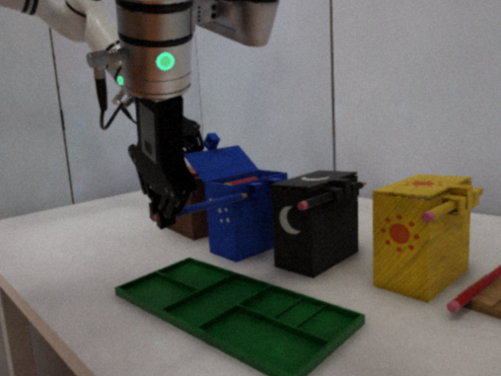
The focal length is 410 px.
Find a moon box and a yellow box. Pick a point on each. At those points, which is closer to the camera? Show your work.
Moon box: pixel (316, 244), depth ≈ 45.0 cm
Yellow box: pixel (397, 256), depth ≈ 39.6 cm
Depths: 39.6 < 45.0
Closer to the camera: yellow box
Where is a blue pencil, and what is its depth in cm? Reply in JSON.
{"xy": [187, 208], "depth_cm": 43.9}
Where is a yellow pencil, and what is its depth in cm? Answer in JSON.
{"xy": [427, 218], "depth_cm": 34.6}
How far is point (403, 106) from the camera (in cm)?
70.3
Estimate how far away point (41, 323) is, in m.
0.413
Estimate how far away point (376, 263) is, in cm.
41.5
